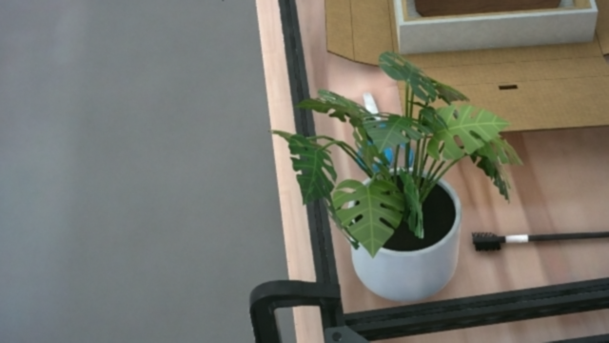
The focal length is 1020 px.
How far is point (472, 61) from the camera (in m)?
1.099
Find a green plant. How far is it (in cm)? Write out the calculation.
Location: (395, 241)
Edge pixels: (334, 223), (482, 108)
Size in pixels = √((482 - 334)² + (223 - 108)²) = 187 px
Actual size ≈ 14.3 cm
Distance from the camera = focal length · actual size / size in pixels = 1020 · 14.3 / 187 = 78.0 cm
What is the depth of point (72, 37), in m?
2.456
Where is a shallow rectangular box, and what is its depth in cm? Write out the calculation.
Location: (461, 36)
Edge pixels: (397, 27), (594, 27)
Size in pixels = 594 - 397 = 197 px
Actual size ≈ 21.1 cm
Distance from the camera = focal length · actual size / size in pixels = 1020 · 21.1 / 197 = 109.2 cm
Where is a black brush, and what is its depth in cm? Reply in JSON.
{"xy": [482, 239], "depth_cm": 94.0}
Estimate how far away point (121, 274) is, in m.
1.985
